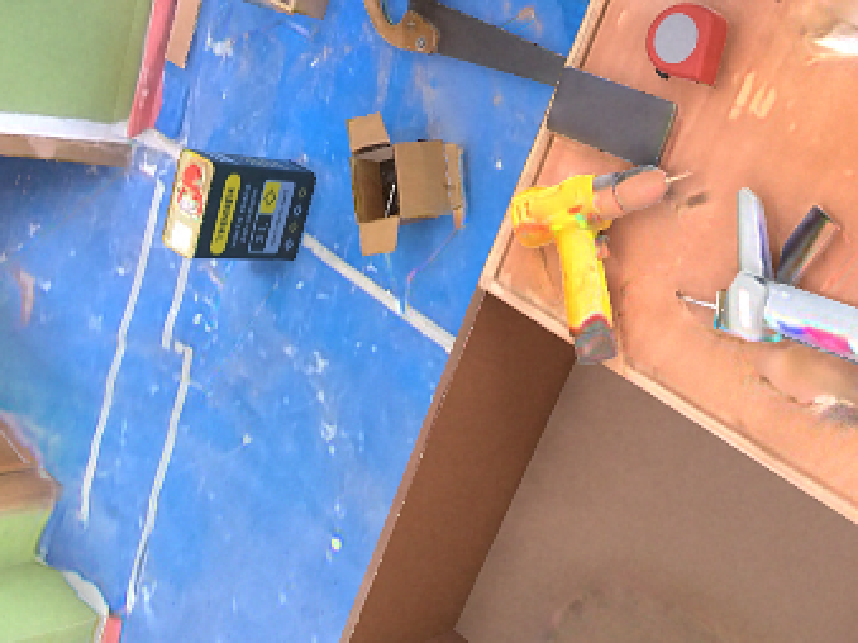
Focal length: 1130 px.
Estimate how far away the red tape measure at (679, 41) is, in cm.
118.9
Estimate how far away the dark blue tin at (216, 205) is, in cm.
202.1
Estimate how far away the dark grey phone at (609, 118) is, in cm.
121.2
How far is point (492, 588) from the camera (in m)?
1.861
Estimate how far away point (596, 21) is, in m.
1.284
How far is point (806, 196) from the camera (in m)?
1.167
